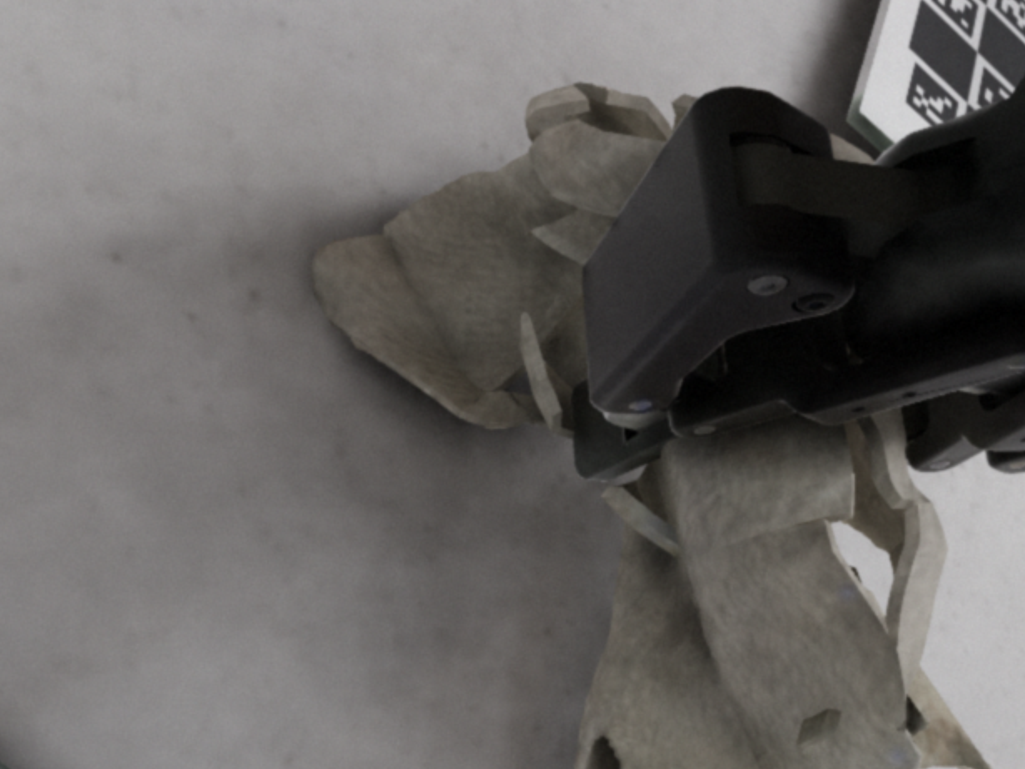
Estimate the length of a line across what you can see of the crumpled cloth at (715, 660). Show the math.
Physical size ≈ 6.5 cm
Edges: (589, 689), (931, 612)
Apparent size = √((931 − 589)² + (689 − 612)²) = 351 px
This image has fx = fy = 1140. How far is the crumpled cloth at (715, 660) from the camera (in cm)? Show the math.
Depth = focal length × physical size / apparent size = 1140 × 6.5 / 351 = 21.1 cm
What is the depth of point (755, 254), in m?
0.14
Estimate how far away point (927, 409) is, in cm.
23.7
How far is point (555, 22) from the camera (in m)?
0.34
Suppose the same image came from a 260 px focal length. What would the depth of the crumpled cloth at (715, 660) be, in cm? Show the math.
Depth = focal length × physical size / apparent size = 260 × 6.5 / 351 = 4.8 cm
